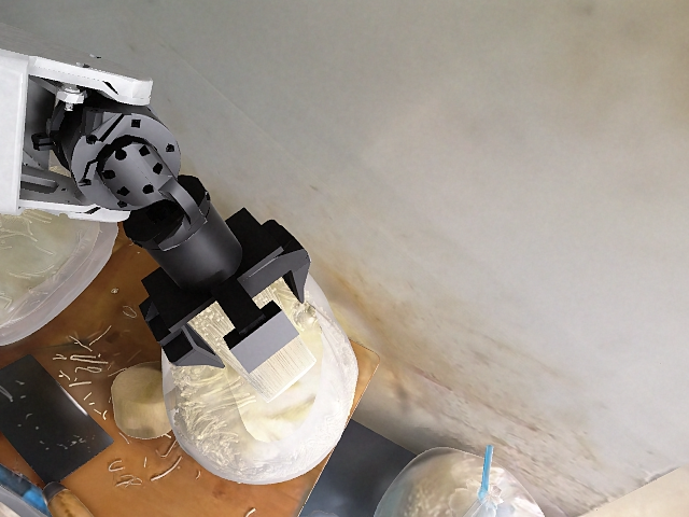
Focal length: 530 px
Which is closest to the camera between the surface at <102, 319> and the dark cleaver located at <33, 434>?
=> the dark cleaver located at <33, 434>
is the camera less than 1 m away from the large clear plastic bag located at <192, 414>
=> yes
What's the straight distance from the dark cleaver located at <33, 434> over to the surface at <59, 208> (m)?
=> 0.425 m
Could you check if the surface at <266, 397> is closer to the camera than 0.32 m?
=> no
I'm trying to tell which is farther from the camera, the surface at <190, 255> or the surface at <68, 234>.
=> the surface at <68, 234>
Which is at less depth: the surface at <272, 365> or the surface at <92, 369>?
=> the surface at <272, 365>
